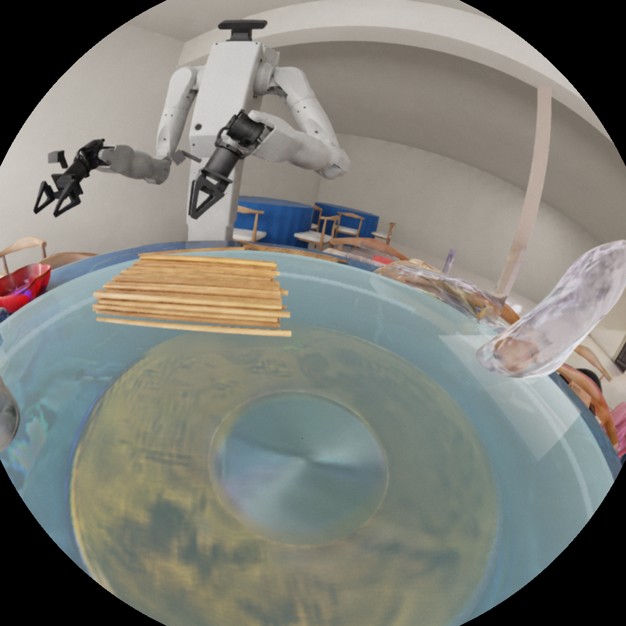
I'm trying to figure out how much farther back the spot at (209, 142) is than the chopstick @ (186, 301). Any idea? (in m) Roughly is fine. Number only.

0.39

What is the depth value of the spot at (211, 327)? (in m) Roughly is fine. Number only.

0.25

How far is the chopstick @ (186, 301) away from the spot at (244, 124)? (in m) Roughly is fine. Number only.

0.38

Looking at this photo, what's the depth of the spot at (276, 76)? (in m) Roughly is fine. Number only.

0.57

whether the spot at (146, 285) is farther from the viewer than the spot at (244, 124)

no

How far does the spot at (263, 49) lie from the point of view of this shot? (in m) Roughly is fine. Number only.

0.52

depth of the spot at (275, 75)
(in m) Roughly is fine. Number only.

0.57

